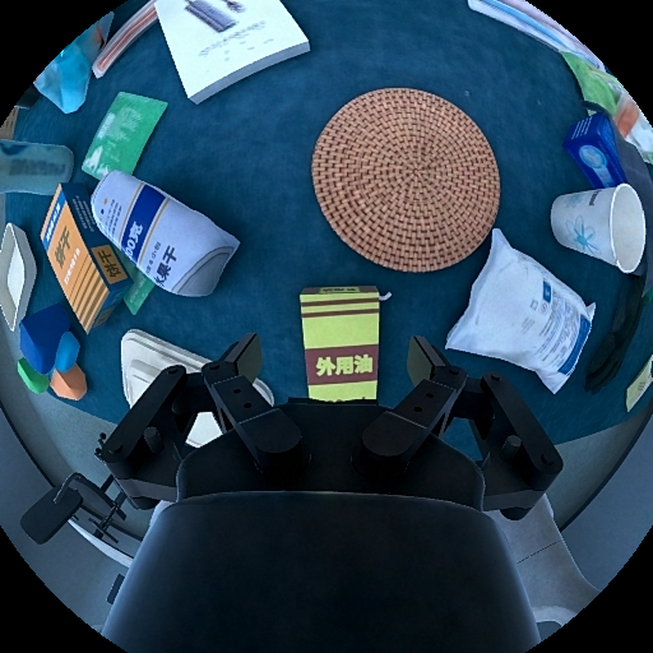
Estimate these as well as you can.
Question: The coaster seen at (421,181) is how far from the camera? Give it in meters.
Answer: 0.171

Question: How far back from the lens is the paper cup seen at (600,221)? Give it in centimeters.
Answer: 10.9

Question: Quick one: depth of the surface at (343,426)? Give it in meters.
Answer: 0.074

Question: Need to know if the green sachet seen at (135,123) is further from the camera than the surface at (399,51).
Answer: yep

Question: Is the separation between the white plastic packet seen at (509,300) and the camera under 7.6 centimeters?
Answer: nope

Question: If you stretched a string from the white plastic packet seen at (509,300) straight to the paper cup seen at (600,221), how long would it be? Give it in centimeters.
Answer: 10.8

